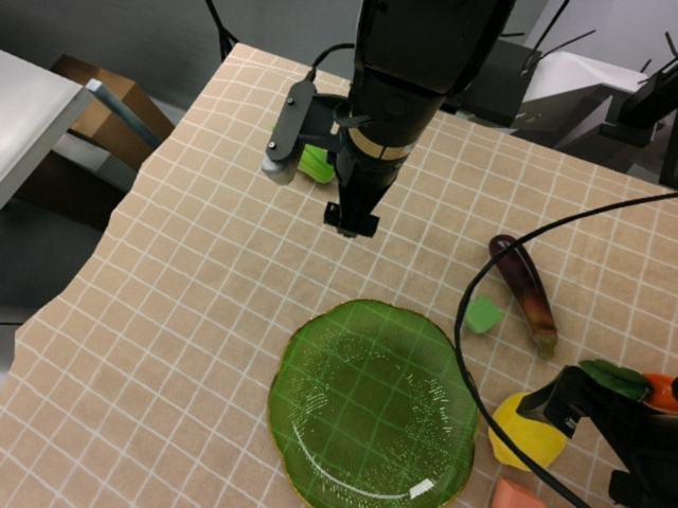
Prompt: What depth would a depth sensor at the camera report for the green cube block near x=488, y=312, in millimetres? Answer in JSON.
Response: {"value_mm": 359}

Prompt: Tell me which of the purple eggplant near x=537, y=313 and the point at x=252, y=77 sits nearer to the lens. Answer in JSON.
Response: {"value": "purple eggplant near x=537, y=313"}

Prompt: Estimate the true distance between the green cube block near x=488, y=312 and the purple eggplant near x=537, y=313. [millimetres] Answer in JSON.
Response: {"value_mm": 60}

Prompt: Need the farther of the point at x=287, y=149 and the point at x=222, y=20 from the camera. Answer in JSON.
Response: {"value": "point at x=222, y=20"}

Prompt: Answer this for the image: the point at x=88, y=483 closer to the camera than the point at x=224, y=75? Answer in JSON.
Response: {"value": true}

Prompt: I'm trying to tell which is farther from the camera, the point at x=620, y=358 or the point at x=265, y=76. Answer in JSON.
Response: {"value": "point at x=265, y=76"}

